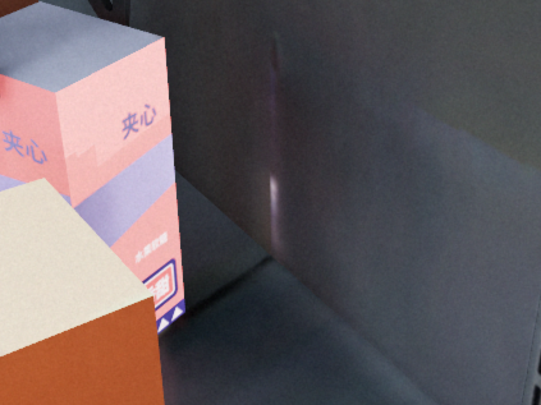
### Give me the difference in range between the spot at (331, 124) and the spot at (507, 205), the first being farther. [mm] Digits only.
116

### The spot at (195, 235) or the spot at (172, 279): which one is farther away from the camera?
spot at (195, 235)

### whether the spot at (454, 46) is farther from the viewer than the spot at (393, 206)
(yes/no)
No

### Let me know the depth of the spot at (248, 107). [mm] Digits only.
681

